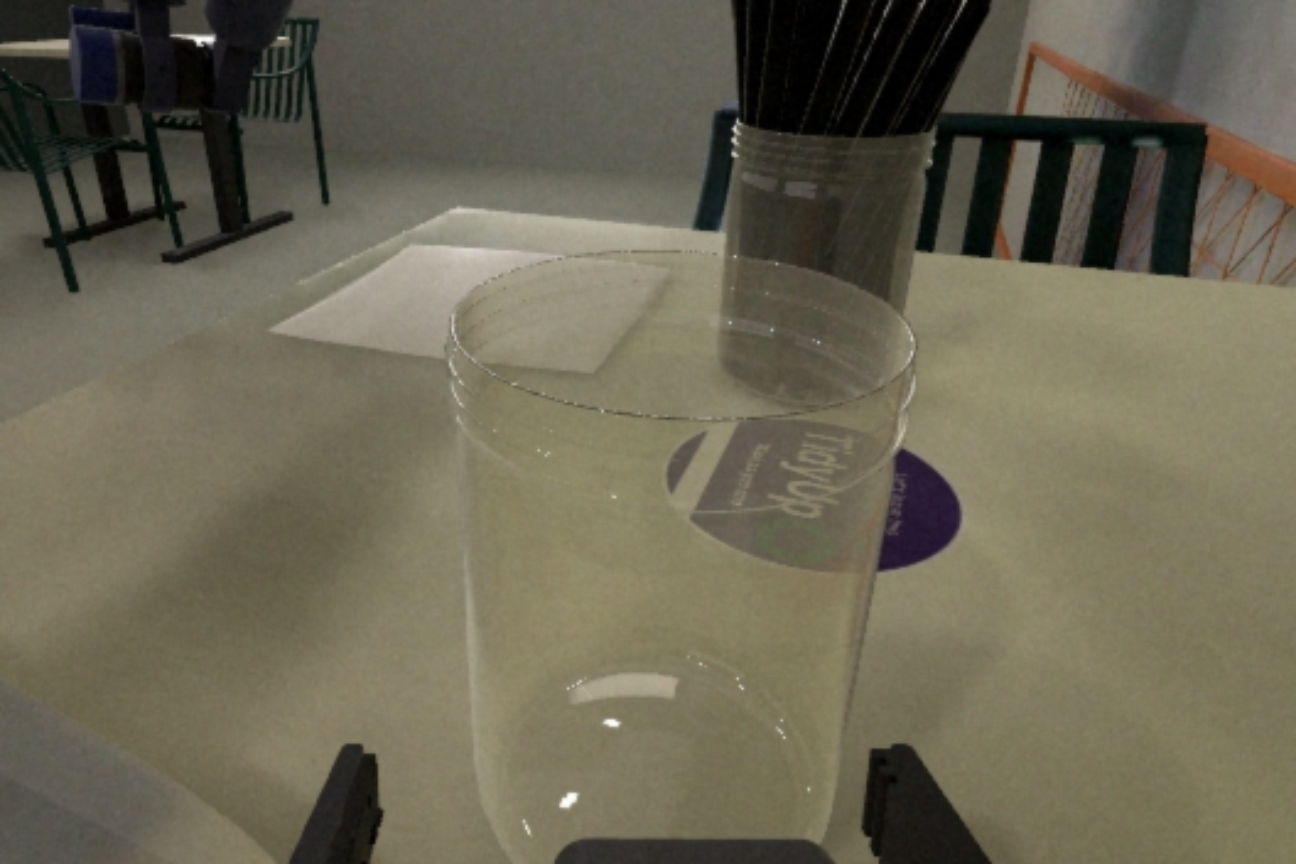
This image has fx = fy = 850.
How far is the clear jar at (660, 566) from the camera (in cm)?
16.9
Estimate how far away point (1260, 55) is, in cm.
117.6
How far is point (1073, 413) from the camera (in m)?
0.425
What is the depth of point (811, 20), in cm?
36.5
